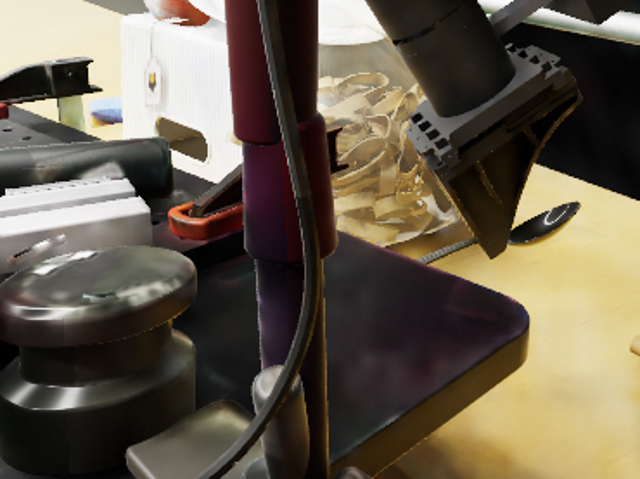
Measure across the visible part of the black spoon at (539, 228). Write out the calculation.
True size: about 5.3 cm
Opposite edges: (508, 244), (579, 208)
Size in the image = sqrt((579 - 508)^2 + (244 - 208)^2) = 80 px
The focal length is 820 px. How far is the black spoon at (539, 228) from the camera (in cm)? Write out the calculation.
Distance from the camera = focal length * true size / size in the image = 820 * 5.3 / 80 = 54.3 cm
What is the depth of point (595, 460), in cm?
46.8
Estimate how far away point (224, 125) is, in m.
0.796
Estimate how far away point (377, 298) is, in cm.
36.6
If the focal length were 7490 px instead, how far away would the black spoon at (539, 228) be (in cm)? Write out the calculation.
Distance from the camera = focal length * true size / size in the image = 7490 * 5.3 / 80 = 496.2 cm
